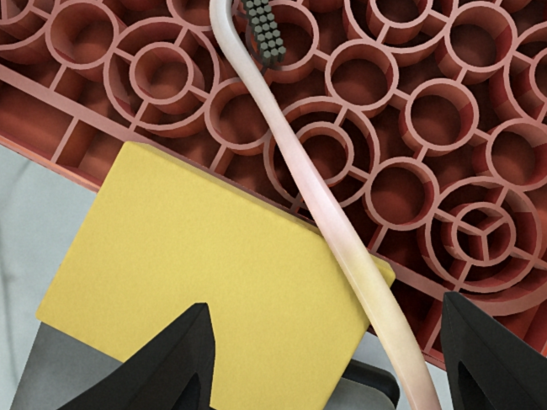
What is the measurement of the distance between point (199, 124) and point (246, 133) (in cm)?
2.1

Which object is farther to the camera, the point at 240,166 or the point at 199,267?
the point at 240,166

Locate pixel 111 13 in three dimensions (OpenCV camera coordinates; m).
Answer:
(-0.065, -0.078, 0.210)

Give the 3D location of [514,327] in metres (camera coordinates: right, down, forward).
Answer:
(0.104, 0.053, 0.213)

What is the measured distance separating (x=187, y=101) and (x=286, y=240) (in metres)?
0.076

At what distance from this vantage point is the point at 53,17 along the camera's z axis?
8.36 inches

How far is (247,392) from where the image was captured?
0.618ft

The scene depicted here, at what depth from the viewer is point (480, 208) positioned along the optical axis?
207 mm

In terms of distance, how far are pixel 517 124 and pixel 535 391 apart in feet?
0.511

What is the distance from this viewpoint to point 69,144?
21.5cm

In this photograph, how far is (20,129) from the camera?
233mm

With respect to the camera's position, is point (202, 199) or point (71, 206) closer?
point (202, 199)

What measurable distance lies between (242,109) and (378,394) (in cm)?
53.7

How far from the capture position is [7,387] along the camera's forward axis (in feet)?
2.870

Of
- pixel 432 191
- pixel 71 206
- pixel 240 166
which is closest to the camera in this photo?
pixel 432 191

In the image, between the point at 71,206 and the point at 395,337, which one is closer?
the point at 395,337

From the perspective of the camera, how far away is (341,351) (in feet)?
0.601

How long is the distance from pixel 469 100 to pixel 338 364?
114mm

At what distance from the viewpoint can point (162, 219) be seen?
0.617 feet

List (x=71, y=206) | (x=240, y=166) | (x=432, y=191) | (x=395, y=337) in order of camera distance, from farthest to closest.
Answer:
(x=71, y=206) > (x=240, y=166) > (x=432, y=191) > (x=395, y=337)

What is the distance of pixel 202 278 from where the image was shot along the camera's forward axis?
0.188 metres

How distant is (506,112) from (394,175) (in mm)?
54

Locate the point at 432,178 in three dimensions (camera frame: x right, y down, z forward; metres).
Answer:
(0.063, -0.010, 0.198)
